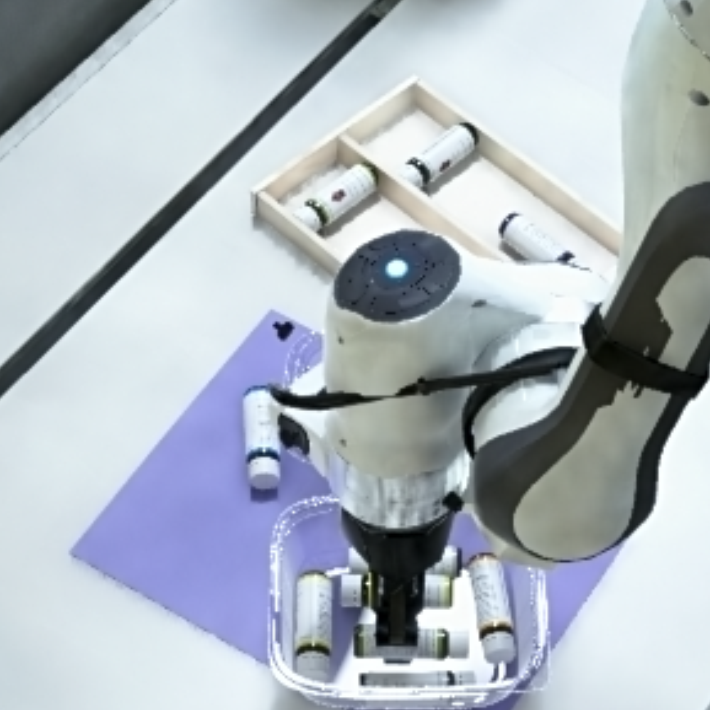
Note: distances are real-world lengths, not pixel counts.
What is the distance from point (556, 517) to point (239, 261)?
58.5 cm

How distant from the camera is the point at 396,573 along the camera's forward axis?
1.342 meters

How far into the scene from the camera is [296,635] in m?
1.461

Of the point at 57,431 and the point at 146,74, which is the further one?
the point at 146,74

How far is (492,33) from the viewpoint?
72.42 inches

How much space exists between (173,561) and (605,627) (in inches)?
12.02

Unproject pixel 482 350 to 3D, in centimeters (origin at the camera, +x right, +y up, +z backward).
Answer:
(7.2, 0.3, -122.7)

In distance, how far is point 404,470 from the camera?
1.257 metres

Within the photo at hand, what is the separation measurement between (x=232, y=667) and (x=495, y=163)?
1.635ft

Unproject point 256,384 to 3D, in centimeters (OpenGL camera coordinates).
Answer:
(-7.3, -2.2, -161.1)

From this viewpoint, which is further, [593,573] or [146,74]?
[146,74]

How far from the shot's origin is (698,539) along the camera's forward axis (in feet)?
5.027

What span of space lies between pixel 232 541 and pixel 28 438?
6.92 inches

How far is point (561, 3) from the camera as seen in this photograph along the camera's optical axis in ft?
6.107

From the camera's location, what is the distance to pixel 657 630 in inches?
58.53

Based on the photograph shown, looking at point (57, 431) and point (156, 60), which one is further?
point (156, 60)

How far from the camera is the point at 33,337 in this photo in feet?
5.388
